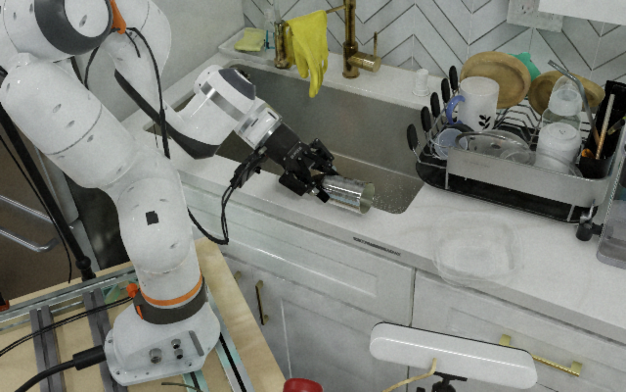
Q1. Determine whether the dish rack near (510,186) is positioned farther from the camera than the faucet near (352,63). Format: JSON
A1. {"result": false}

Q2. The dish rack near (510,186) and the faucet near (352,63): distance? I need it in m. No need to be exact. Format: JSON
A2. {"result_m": 0.6}

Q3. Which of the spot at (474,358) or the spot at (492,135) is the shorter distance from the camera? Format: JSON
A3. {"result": "spot at (474,358)"}

